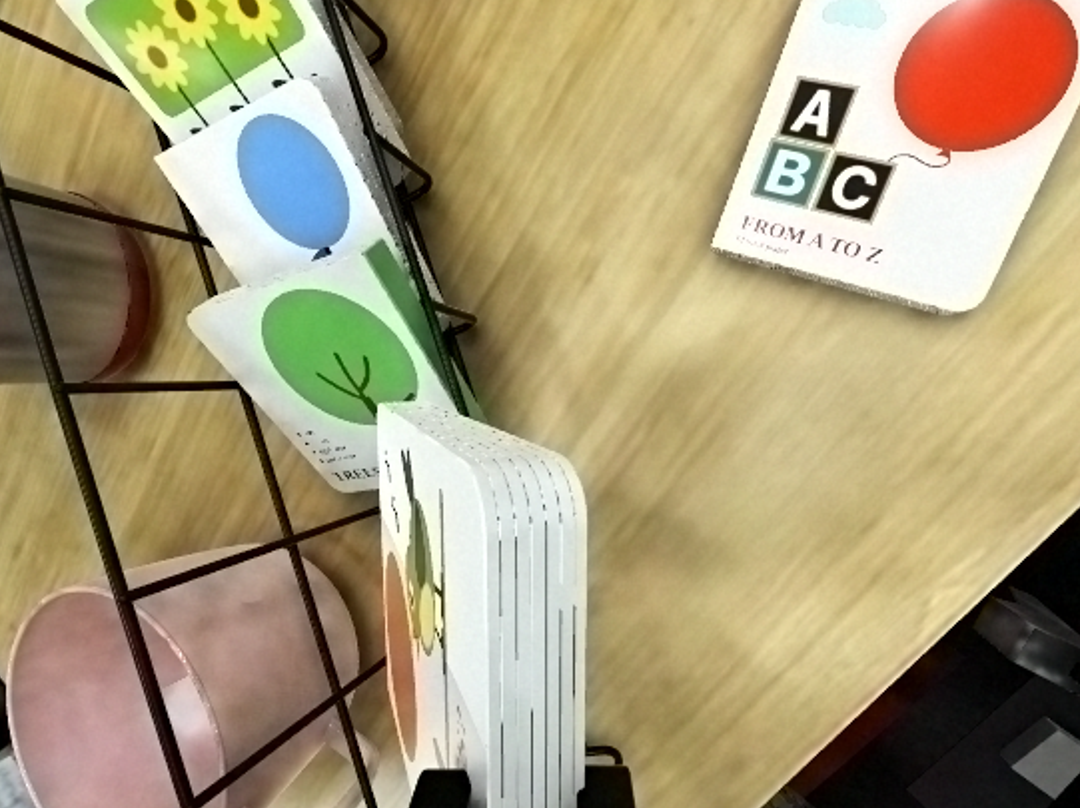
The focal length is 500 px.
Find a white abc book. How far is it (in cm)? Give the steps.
Position in the image: (943, 84)
Opposite edges: (775, 67), (1047, 168)
Span in pixels = √((1047 − 775)² + (168 − 67)²) = 290 px
Physical span ≈ 9.0 cm
Depth = focal length × physical span / span in pixels = 500 × 9.0 / 290 = 15.5 cm
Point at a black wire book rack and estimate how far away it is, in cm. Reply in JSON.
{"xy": [62, 394], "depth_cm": 15.4}
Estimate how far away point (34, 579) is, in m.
0.347
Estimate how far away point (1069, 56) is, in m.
0.149
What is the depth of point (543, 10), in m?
0.209
